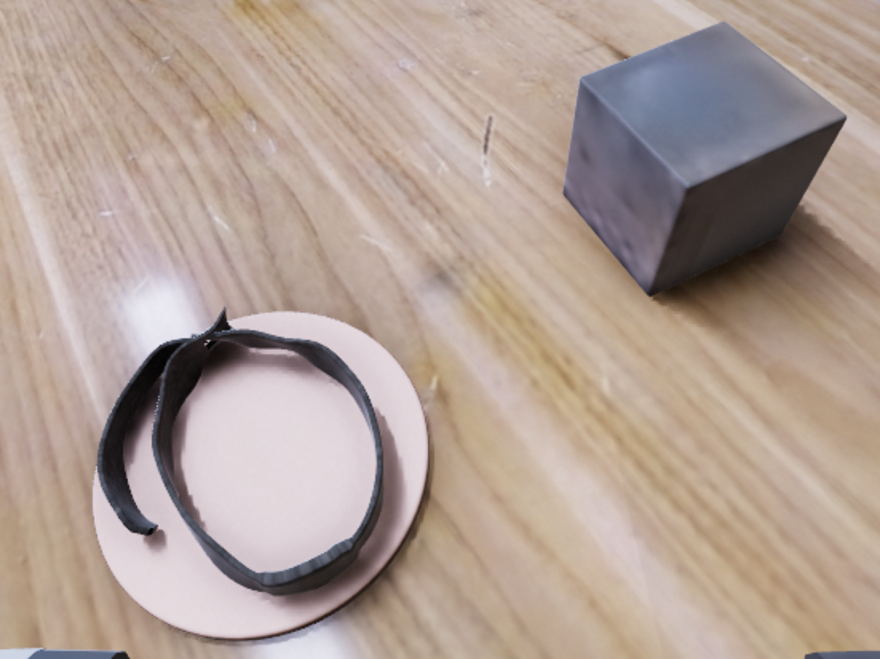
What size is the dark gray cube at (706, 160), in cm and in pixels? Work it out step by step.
Actual size ≈ 7.4 cm
Edge pixels: (653, 47), (749, 250)
Size in pixels = √((749 − 653)² + (250 − 47)²) = 225 px
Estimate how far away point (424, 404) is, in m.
0.214
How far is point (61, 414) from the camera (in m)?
0.222
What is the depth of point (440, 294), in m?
0.237
